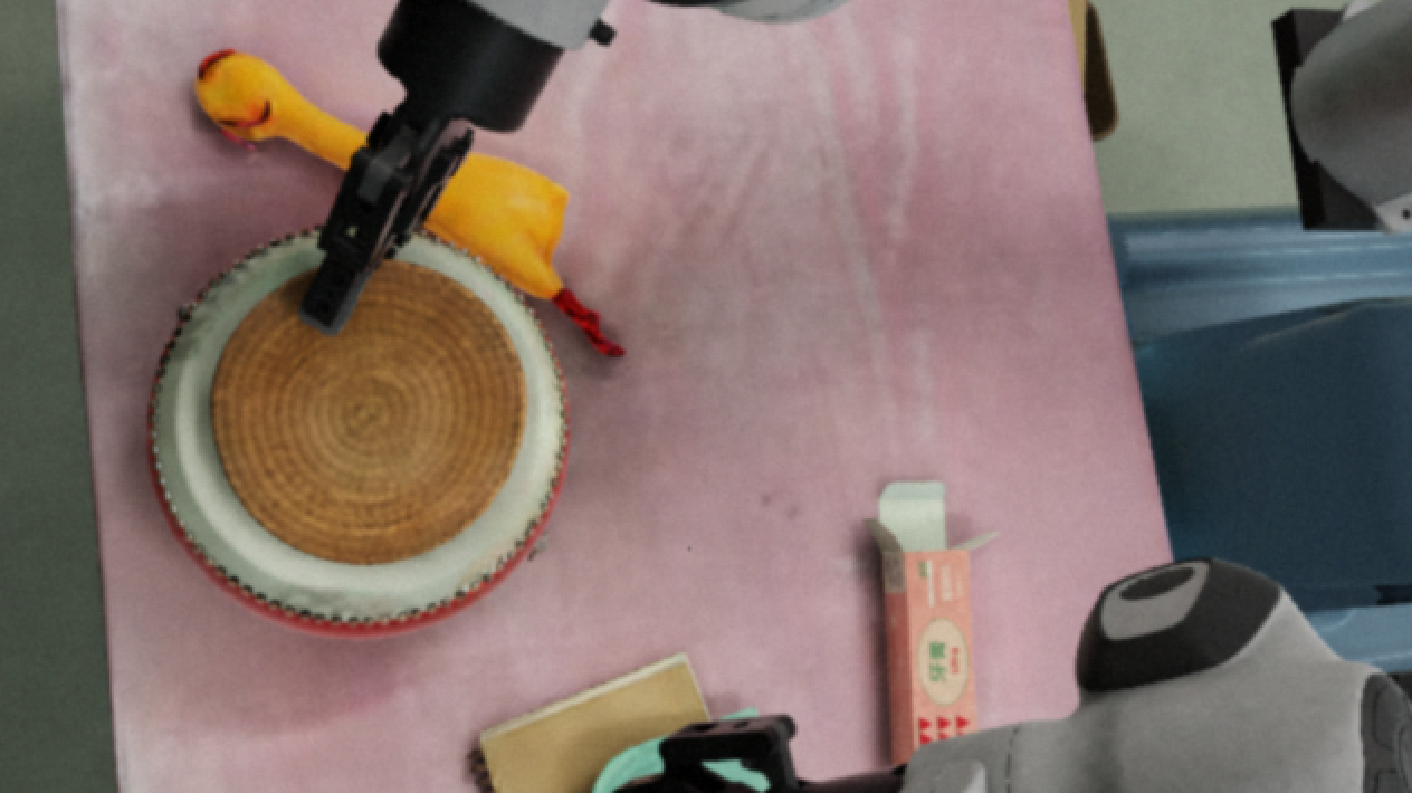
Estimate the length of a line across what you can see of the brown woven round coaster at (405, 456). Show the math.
Actual size ≈ 15.5 cm
Edges: (212, 429), (526, 397)
Size in the image = √((526 − 212)² + (429 − 397)²) = 316 px
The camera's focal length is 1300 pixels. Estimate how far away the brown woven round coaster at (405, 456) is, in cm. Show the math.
Depth = focal length × actual size ÷ size in the image = 1300 × 15.5 ÷ 316 = 63.8 cm
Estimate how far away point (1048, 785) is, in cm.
47.9
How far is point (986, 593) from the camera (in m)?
0.876
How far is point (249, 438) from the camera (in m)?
0.643
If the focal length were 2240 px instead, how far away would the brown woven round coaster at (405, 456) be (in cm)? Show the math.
Depth = focal length × actual size ÷ size in the image = 2240 × 15.5 ÷ 316 = 109.9 cm
